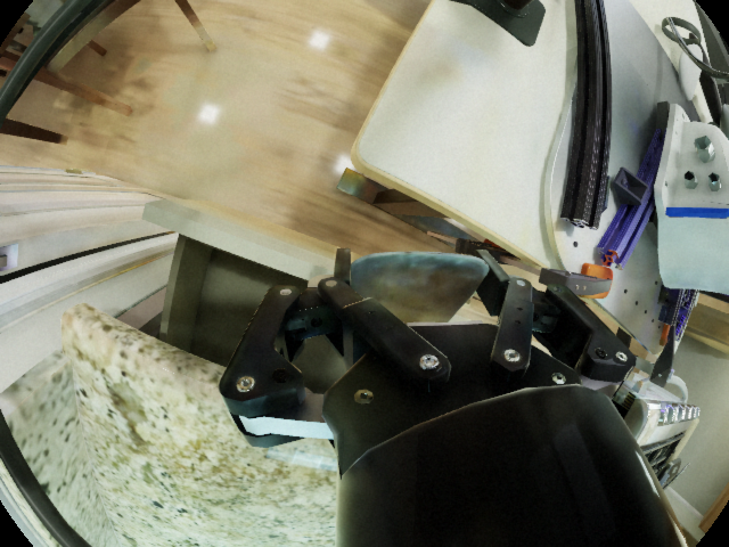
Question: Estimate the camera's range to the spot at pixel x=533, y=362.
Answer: Approx. 82 mm.

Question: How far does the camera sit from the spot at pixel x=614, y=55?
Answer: Approx. 178 mm.

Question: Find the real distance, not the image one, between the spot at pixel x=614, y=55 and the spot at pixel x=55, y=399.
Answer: Approx. 603 mm.

